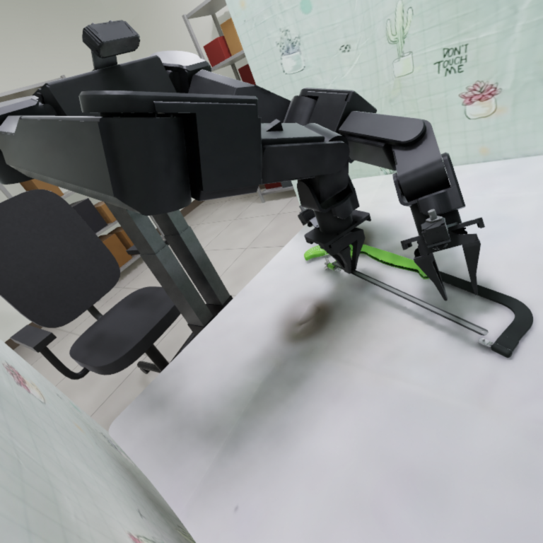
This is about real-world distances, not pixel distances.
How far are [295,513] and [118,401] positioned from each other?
173.2 cm

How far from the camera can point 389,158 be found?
0.502 metres

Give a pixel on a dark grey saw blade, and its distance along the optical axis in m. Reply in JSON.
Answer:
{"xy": [472, 327], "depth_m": 0.404}

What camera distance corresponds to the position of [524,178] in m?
0.684

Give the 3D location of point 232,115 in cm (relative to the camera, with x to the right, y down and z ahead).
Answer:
(-4.0, -15.9, 32.2)

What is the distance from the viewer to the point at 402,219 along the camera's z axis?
2.416ft

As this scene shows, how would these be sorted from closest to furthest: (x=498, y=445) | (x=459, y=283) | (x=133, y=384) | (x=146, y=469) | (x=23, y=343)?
(x=498, y=445) < (x=146, y=469) < (x=459, y=283) < (x=23, y=343) < (x=133, y=384)

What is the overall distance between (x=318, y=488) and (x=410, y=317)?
0.276 m

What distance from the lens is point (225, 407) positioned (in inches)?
19.25

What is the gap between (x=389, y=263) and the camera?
0.615 meters

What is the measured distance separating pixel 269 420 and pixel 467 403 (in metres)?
0.249

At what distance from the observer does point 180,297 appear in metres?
0.899

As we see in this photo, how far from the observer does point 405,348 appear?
17.77 inches

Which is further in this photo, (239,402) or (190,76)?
(190,76)

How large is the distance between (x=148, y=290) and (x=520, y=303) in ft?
5.024

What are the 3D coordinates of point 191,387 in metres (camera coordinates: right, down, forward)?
(-0.139, 0.203, 0.553)

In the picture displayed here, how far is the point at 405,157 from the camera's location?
452 mm

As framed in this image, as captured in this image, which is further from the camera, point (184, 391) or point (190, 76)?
point (190, 76)
